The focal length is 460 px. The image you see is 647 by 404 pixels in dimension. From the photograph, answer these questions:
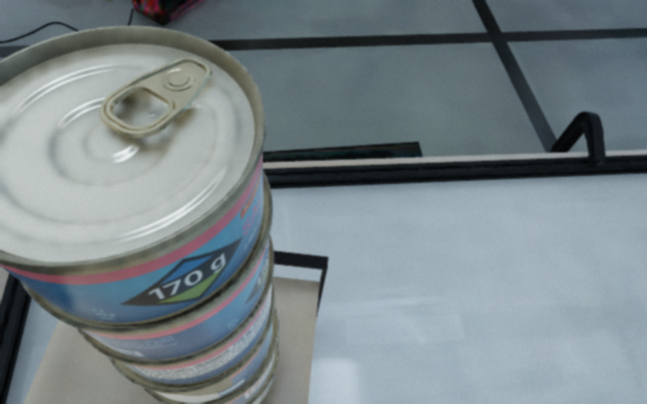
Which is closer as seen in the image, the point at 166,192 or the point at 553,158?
the point at 166,192

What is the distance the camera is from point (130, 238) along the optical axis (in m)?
0.11

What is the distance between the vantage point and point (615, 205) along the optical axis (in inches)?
24.73

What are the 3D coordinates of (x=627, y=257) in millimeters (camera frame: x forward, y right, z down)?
(584, 389, 71)

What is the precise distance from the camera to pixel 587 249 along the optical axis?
58.6 cm

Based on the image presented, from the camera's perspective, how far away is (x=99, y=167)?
0.400 ft

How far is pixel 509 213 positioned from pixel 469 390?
0.792ft

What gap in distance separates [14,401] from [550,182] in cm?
68.6

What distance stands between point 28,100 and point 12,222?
4.3cm

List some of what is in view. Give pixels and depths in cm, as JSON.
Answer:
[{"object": "gold topped can", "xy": [121, 214], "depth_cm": 11.2}]

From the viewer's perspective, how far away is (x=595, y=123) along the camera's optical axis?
25.34 inches

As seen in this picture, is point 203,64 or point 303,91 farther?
point 303,91

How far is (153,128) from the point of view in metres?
0.12

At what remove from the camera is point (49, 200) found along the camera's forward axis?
0.11m

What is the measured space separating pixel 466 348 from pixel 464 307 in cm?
4.8

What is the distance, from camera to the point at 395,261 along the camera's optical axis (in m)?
0.56

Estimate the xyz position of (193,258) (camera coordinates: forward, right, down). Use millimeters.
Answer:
(117, -33, 14)

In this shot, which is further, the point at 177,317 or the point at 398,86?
the point at 398,86
